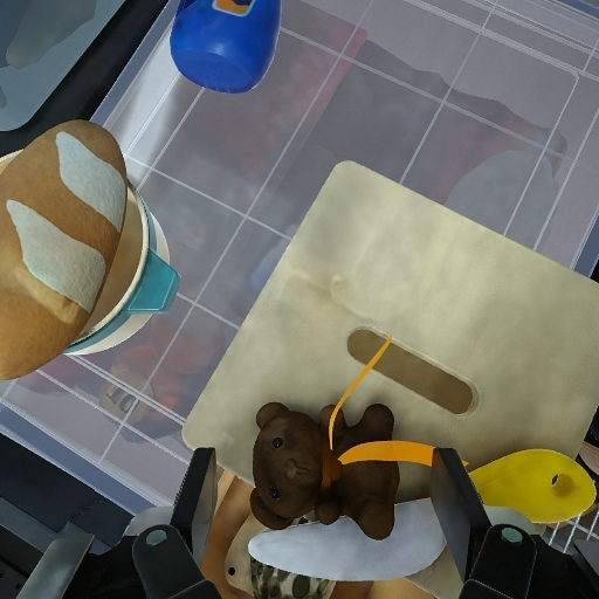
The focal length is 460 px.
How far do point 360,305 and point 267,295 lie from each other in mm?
42

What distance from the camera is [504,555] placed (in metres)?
0.112

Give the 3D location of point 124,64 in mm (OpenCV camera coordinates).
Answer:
(-158, -212, 417)

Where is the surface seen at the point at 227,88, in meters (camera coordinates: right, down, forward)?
(-0.052, -0.152, 0.333)

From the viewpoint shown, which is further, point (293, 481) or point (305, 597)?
point (305, 597)

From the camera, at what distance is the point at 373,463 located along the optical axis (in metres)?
0.165

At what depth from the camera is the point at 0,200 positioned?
21.8cm

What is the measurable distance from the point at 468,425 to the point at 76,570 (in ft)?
0.491

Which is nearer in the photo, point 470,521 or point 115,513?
point 470,521

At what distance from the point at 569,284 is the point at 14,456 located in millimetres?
472

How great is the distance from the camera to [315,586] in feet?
0.787

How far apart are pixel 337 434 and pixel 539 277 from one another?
0.374 ft

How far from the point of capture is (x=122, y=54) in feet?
1.348

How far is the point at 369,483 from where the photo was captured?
162 millimetres

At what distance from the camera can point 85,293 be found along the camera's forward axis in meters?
0.236

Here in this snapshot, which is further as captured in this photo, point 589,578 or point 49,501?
point 49,501

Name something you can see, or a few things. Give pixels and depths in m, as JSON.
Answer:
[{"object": "brown toy bear", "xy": [351, 486], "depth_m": 0.163}]

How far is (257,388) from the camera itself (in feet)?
0.648
